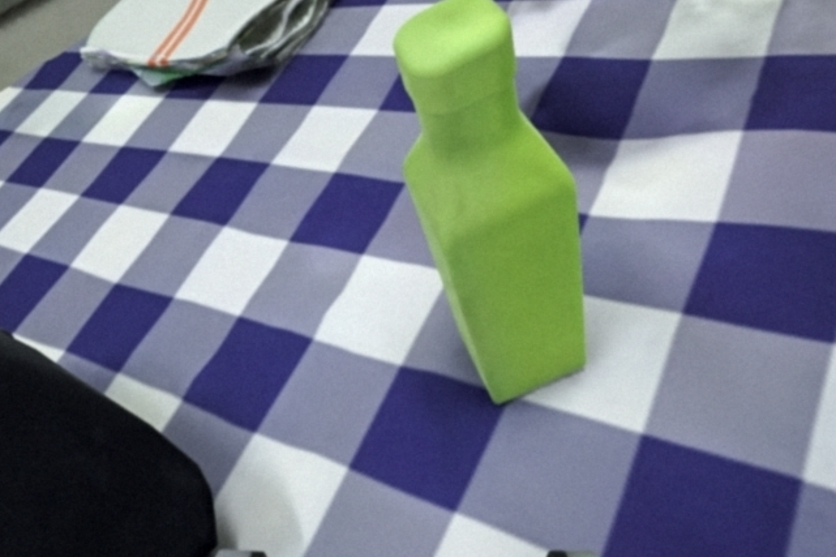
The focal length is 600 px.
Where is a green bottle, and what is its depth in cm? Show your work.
Location: (467, 157)
Edge pixels: (420, 219), (567, 167)
Span in pixels = sqrt((567 - 420)^2 + (219 - 167)^2) = 156 px
Physical span ≈ 3.5 cm
Distance = focal length * physical span / span in pixels = 600 * 3.5 / 156 = 13.5 cm
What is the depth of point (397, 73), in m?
0.318
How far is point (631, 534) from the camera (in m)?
0.165
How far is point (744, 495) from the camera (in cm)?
16.1
